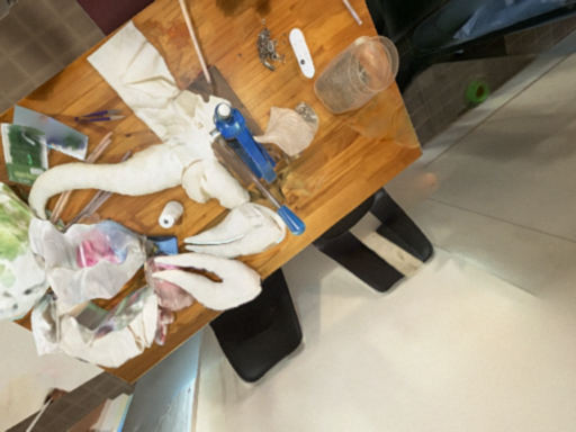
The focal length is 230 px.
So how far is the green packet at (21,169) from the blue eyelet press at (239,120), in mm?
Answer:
573
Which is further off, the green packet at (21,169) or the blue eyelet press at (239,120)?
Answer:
green packet
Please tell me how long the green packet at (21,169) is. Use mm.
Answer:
140
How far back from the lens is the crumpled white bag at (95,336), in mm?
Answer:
629
